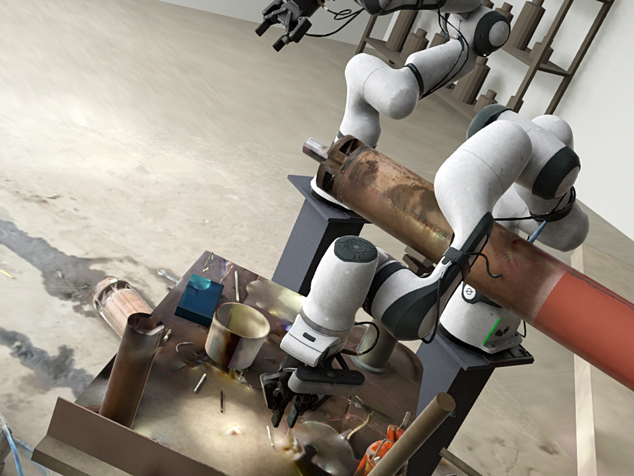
### the depth at the upright rusty pipe @ [122, 380] (meters)? Answer in a sentence.
The photo places the upright rusty pipe @ [122, 380] at a depth of 1.23 meters.

### The spot at [486, 216] — depth (meters)? Answer in a sentence.
From the lens, the spot at [486, 216] is about 1.35 meters away.

### Less than 1.2 meters between the lens and the blue box @ [192, 307]? True or false?
False.

### Tell me the distance between the round open container @ [238, 320] and the upright rusty pipe @ [122, 380]. In meters, please. Answer in a sentence.
The round open container @ [238, 320] and the upright rusty pipe @ [122, 380] sit about 0.42 meters from each other.

### Is distance camera to the post @ [437, 413] smaller than 0.5 meters? True or false?
False.

### In the actual world, the spot at [436, 319] is how far from the post @ [437, 413] (meters)? Answer in a sentence.
Going straight from the spot at [436, 319] to the post @ [437, 413] covers 0.35 meters.

### distance camera the round open container @ [238, 320]
In meters, please. Answer in a sentence.
The camera sees the round open container @ [238, 320] at a depth of 1.63 meters.

### Give the depth of the spot at [474, 191] relative to the camera. In meters, please. Answer in a sentence.
Seen from the camera, the spot at [474, 191] lies at a depth of 1.36 meters.

